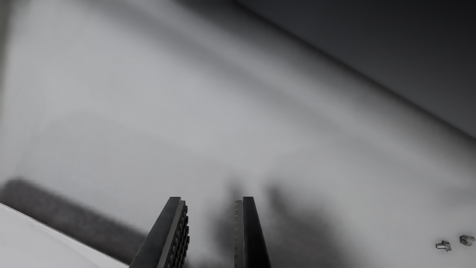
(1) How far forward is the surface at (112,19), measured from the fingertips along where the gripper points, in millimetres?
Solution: About 145 millimetres.
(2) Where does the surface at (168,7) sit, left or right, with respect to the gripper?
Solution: Left.
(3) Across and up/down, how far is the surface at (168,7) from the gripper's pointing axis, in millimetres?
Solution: 43 millimetres left, then 97 millimetres up.
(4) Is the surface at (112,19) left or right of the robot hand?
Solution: Left.
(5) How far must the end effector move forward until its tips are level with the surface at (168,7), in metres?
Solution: About 0.140 metres.
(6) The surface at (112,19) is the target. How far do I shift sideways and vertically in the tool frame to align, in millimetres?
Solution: 90 millimetres left, then 88 millimetres up.
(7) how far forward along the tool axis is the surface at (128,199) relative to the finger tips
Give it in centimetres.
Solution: About 11.0 centimetres.
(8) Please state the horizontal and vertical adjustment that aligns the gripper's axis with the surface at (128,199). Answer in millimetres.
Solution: 83 millimetres left, then 57 millimetres down.
